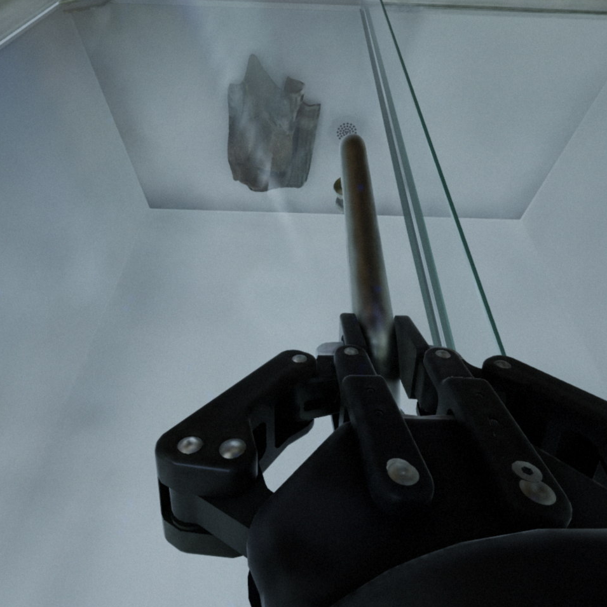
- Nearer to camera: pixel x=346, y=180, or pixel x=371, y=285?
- Pixel x=371, y=285
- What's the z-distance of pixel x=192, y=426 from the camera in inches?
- Roughly 3.5 inches
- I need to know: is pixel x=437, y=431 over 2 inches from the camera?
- Yes
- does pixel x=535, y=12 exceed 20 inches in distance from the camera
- Yes
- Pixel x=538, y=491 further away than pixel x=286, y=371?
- No
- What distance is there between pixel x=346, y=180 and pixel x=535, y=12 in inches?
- Roughly 44.1 inches
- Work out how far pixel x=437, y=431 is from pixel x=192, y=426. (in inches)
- Roughly 2.4 inches
